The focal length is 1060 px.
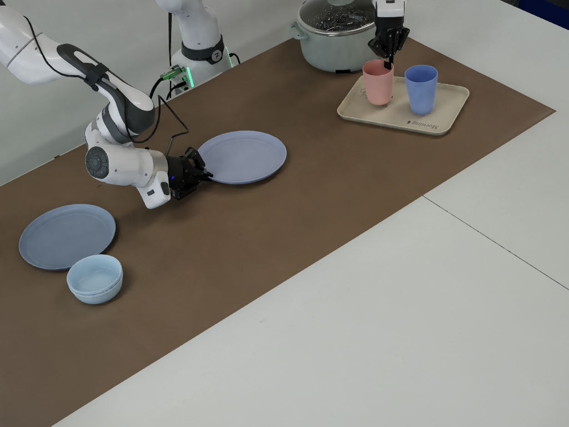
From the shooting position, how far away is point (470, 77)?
9.155 ft

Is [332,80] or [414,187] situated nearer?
[414,187]

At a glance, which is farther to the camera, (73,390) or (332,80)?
(332,80)

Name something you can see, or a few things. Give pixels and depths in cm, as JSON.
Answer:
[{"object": "lavender-blue plate", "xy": [260, 149], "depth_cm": 264.4}, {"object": "light blue bowl", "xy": [83, 282], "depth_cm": 232.9}, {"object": "blue cup", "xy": [418, 94], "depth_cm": 262.9}]

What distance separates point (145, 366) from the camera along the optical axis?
7.005ft

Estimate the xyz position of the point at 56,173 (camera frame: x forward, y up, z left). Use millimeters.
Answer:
(2678, 101, 578)

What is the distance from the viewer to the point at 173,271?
2344mm

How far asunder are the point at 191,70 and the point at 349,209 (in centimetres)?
84.7

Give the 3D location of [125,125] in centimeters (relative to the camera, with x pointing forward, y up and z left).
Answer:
(228.8, 19.1, 34.5)

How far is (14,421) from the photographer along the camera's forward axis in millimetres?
2064

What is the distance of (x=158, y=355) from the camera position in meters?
2.154

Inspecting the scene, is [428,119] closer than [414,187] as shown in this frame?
No

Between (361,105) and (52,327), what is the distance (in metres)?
1.001

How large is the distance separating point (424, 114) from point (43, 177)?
97.7 cm

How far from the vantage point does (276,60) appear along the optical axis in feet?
9.740

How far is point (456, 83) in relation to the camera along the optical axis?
2778 mm

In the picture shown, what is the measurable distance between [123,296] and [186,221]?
26.7 cm

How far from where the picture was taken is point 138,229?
2469mm
